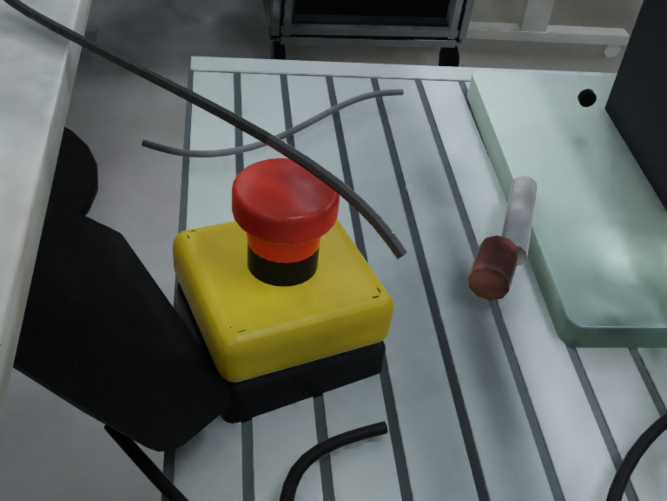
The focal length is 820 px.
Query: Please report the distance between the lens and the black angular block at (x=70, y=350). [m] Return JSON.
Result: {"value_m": 0.318}
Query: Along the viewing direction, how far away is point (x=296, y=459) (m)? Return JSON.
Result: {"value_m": 0.321}
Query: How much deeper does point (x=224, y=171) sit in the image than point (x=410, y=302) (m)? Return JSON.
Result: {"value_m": 0.061}
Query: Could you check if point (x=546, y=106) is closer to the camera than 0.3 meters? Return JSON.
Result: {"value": false}
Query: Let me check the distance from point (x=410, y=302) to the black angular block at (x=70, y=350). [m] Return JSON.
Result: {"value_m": 0.158}
